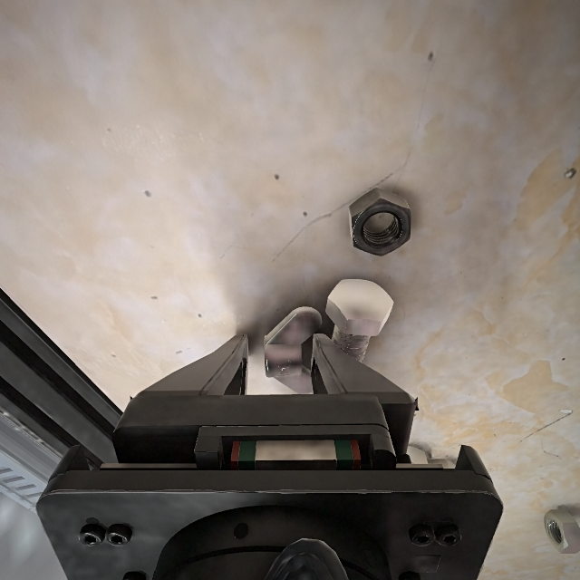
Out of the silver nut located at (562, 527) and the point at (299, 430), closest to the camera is the point at (299, 430).
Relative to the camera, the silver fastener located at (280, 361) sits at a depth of 170 millimetres.
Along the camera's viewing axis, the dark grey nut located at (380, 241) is 144 millimetres out.
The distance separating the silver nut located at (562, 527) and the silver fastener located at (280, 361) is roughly 253 millimetres.
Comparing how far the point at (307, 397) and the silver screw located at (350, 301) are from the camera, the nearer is the point at (307, 397).
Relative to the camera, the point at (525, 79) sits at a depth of 120 millimetres.
